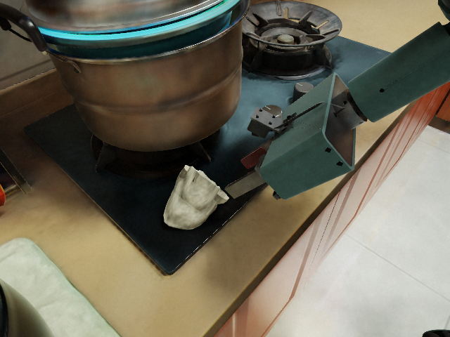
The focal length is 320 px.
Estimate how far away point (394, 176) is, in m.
1.545
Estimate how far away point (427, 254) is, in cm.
126.1
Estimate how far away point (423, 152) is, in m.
1.657
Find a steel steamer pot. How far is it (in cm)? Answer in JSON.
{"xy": [146, 100], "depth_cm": 38.3}
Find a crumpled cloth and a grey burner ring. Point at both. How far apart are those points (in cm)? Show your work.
Crumpled cloth: at (196, 187), depth ≈ 43.2 cm
Grey burner ring: at (323, 13), depth ≈ 77.7 cm
Difference across the image ≈ 49.5 cm
Depth difference = 77.7 - 43.2 = 34.5 cm
Straight-line distance = sqrt(difference across the image^2 + depth difference^2) = sqrt(49.5^2 + 34.5^2) = 60.3 cm
